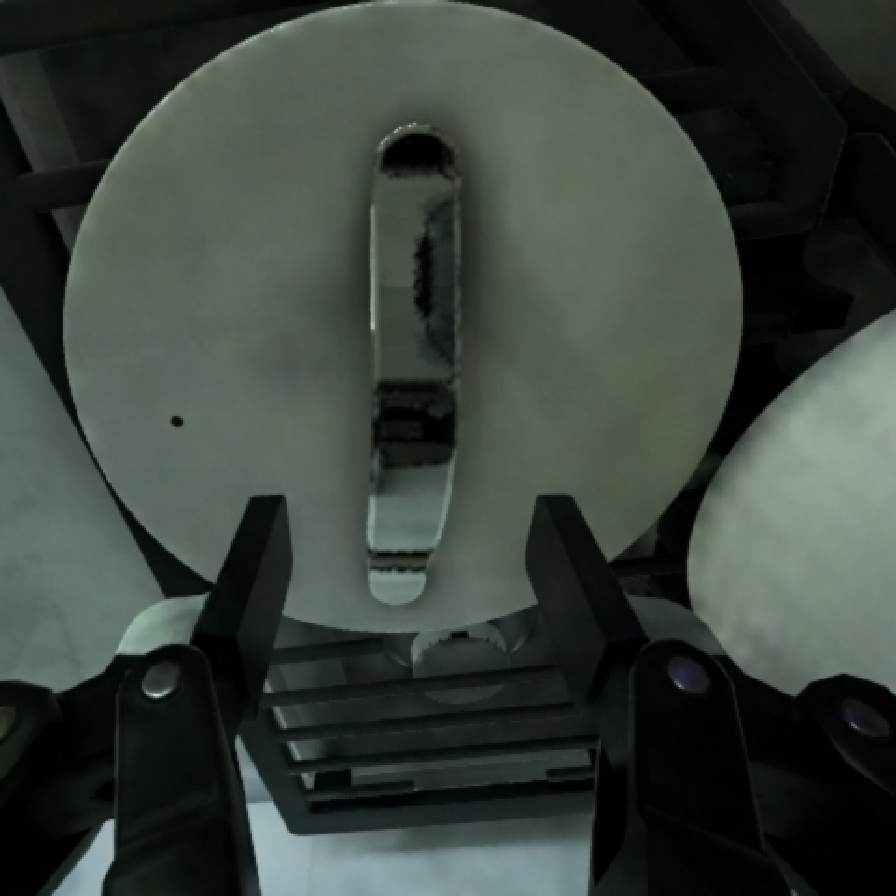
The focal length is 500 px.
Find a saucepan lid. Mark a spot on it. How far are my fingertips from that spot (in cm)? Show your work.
Where the fingertips would meet: at (409, 515), depth ≈ 11.5 cm
Saucepan lid: at (318, 223), depth ≈ 12.6 cm
Ahead = object depth − fingertip depth = 12.6 − 11.5 = 1.1 cm
Right of the fingertips ≈ -2.2 cm
Down from the fingertips ≈ -7.2 cm
Straight-line distance = √(ahead² + right² + down²) = √(1.1² + (-2.2)² + (-7.2)²) = 7.6 cm
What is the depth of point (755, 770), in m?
0.064
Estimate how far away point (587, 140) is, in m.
0.118
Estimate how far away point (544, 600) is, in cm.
10.3
